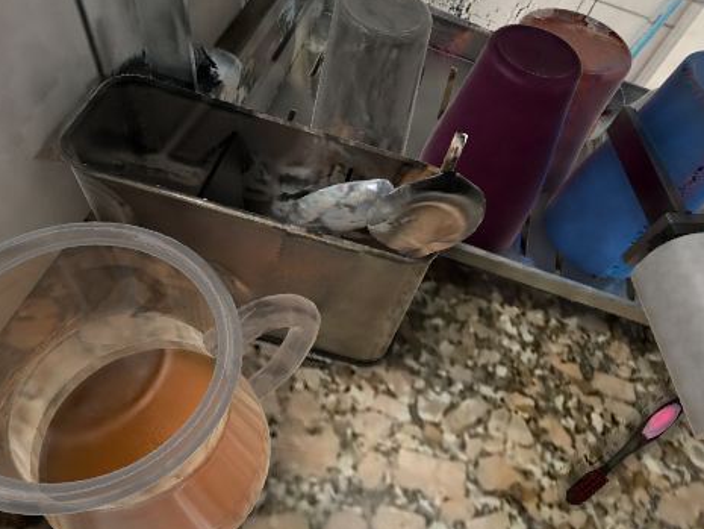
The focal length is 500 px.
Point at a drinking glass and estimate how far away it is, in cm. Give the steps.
Location: (348, 90)
Edge pixels: (325, 53), (420, 74)
Apparent size = √((420 - 325)² + (74 - 53)²) = 97 px
Physical size ≈ 6.0 cm
Distance = focal length · physical size / apparent size = 500 · 6.0 / 97 = 30.9 cm
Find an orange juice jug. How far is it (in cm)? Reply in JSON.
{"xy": [38, 332], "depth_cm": 17.0}
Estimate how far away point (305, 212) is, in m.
0.202
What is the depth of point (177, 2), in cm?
23.3
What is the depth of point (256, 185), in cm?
29.5
